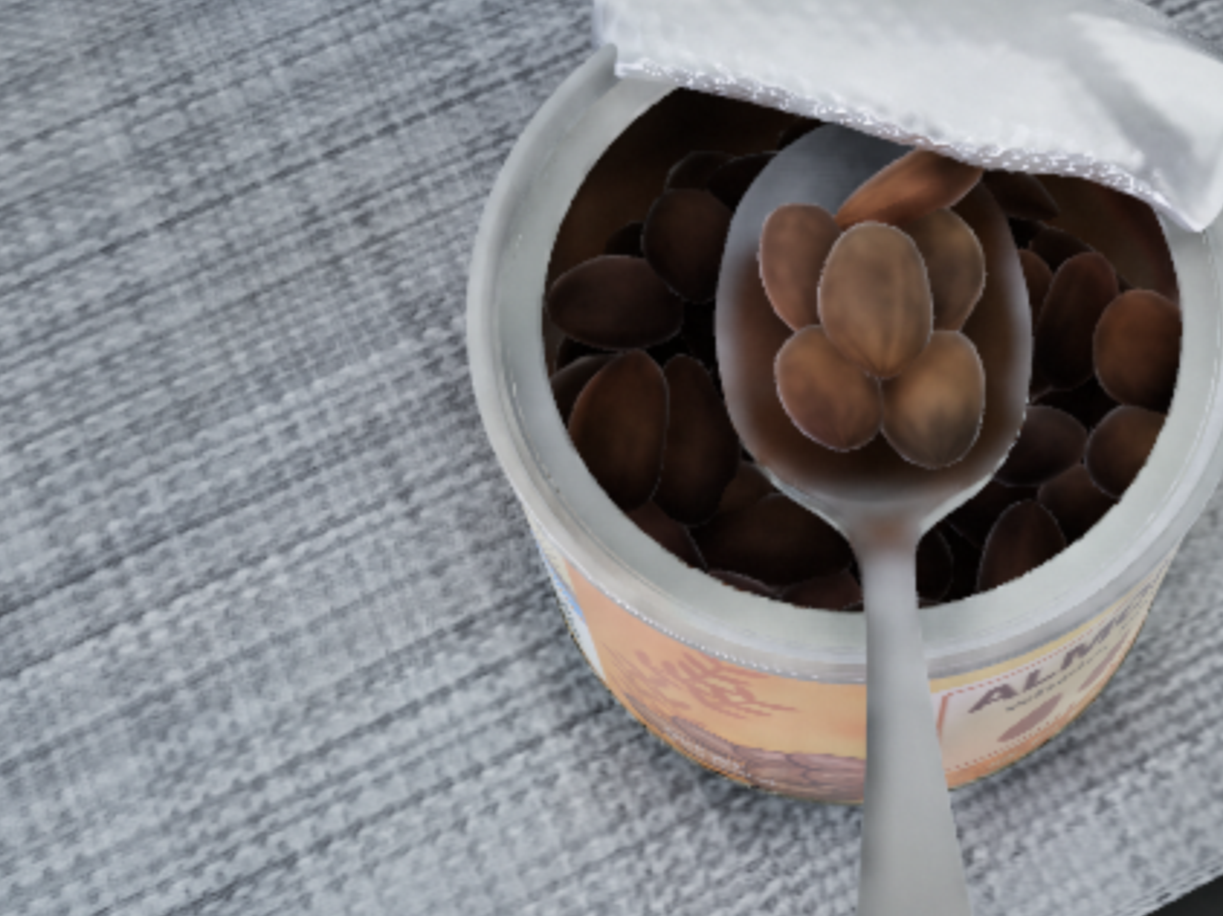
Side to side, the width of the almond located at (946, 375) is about 1 centimetre.
